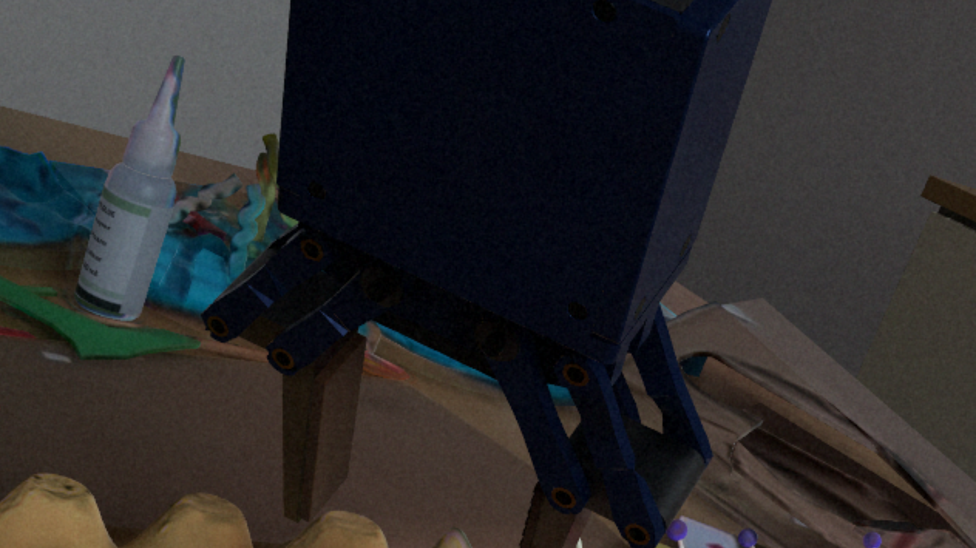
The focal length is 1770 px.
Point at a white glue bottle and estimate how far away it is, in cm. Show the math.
Position in the image: (122, 229)
Edge pixels: (91, 232), (158, 253)
Size in pixels = √((158 - 91)² + (253 - 232)²) = 70 px
True size ≈ 3.2 cm
Distance = focal length · true size / size in pixels = 1770 · 3.2 / 70 = 80.9 cm
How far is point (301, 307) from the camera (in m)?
0.422
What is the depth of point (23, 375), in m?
0.694
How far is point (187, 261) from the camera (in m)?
0.925
